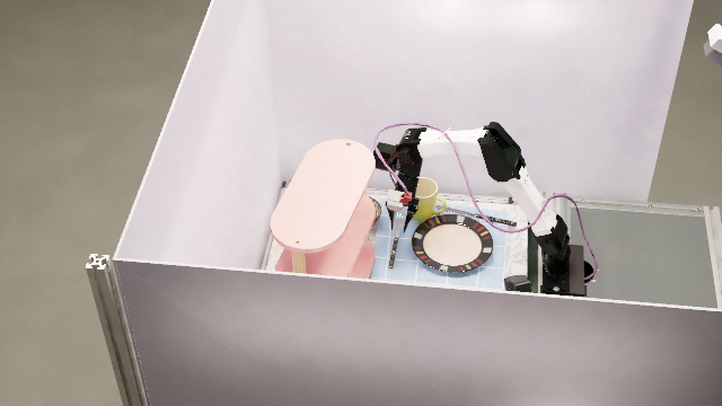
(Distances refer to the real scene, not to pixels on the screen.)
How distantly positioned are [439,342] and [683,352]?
38.2 centimetres

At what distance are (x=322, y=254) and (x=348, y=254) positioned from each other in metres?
0.065

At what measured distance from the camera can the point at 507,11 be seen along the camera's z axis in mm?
2784

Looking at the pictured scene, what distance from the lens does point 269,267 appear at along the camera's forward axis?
2982 mm

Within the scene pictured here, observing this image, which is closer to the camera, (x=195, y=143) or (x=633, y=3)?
(x=195, y=143)

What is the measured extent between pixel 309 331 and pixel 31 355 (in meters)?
2.213

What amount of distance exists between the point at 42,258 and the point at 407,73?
180.0 cm

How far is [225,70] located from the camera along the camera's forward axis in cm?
242.1

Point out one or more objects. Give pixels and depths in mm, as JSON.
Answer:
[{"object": "pink shelf", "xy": [324, 235], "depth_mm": 2565}]

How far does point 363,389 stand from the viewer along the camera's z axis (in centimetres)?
189.8

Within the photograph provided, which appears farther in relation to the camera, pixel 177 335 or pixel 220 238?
pixel 220 238

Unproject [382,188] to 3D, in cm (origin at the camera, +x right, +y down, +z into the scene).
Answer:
(6.5, -4.2, 325.0)

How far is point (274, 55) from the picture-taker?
295.5cm

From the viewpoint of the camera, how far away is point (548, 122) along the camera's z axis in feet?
9.889

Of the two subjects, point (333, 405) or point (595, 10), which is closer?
point (333, 405)

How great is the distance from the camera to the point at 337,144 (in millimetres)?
2796

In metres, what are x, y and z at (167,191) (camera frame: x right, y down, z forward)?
(-0.355, -0.022, 2.022)

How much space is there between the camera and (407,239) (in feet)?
9.990
